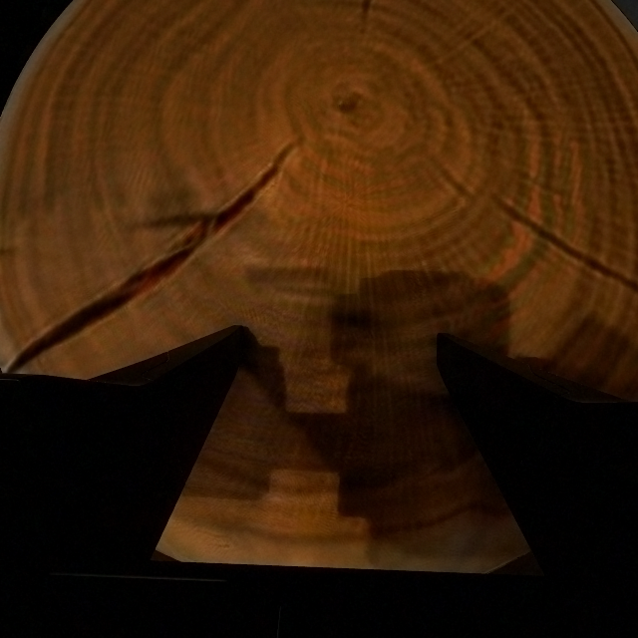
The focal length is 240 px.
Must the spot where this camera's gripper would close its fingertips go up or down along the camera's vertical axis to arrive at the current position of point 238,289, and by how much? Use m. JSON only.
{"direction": "up", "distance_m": 0.023}

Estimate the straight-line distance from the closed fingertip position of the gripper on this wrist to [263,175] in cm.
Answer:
8.2

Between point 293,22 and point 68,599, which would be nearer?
point 68,599

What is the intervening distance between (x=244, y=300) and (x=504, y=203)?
0.123 m

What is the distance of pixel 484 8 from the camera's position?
0.375 feet

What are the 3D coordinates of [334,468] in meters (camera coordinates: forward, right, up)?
(0.104, 0.007, -0.064)

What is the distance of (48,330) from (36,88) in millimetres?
117

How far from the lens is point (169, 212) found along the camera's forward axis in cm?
11.0

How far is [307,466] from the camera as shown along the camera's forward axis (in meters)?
0.104

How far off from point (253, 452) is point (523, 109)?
19.5 cm

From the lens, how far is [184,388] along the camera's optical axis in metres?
0.068

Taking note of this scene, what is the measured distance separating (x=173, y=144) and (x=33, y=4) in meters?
0.467

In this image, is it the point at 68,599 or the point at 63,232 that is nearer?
the point at 68,599

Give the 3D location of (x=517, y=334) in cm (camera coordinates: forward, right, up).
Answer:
(10.6, 8.6, -0.7)

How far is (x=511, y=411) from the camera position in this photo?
0.225ft

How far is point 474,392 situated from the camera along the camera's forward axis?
0.083 metres

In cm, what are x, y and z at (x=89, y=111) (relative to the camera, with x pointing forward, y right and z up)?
(11.4, -10.7, 9.7)

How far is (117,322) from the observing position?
10.8 centimetres

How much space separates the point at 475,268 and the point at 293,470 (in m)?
0.118

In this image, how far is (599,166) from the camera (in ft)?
0.361

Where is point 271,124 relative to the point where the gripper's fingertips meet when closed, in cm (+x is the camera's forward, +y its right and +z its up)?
(0.2, -3.1, 9.9)

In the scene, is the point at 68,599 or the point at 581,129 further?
the point at 581,129

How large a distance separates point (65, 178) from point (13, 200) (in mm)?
28

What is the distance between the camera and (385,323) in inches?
4.18

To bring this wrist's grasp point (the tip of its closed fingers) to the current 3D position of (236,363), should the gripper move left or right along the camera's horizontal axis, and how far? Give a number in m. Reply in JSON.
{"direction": "left", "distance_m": 0.043}
